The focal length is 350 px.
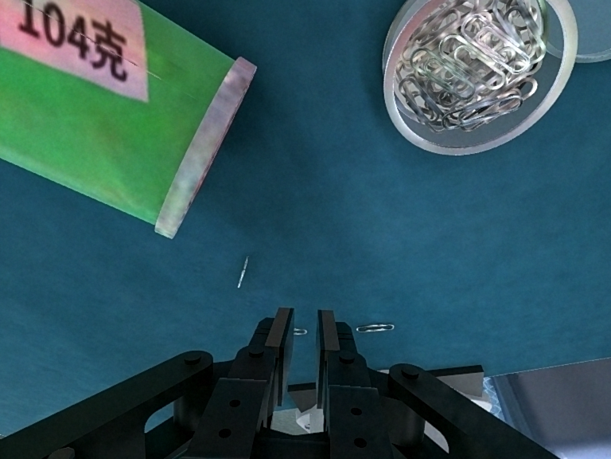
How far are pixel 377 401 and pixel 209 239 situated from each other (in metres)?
0.153

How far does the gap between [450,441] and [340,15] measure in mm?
144

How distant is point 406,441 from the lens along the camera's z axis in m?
0.098

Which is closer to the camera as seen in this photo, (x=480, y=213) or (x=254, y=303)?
(x=480, y=213)

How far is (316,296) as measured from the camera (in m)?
0.240

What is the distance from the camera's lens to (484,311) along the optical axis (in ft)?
0.804

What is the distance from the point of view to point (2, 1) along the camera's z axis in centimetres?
8.4

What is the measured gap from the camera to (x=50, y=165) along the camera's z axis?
0.102 metres

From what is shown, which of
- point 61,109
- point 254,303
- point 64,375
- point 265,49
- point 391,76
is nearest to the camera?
point 61,109

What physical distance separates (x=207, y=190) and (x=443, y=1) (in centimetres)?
13.5

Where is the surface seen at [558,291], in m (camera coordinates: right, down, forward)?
(0.168, 0.041, 0.229)

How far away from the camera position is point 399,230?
0.658ft

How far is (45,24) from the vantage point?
0.286 ft

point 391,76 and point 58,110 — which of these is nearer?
point 58,110

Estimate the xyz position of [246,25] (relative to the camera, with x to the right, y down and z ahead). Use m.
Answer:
(-0.023, -0.080, 0.137)

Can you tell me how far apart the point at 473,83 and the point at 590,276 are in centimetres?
17.0

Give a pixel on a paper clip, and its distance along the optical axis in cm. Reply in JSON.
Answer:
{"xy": [436, 80], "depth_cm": 12.4}

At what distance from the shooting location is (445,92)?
130 millimetres
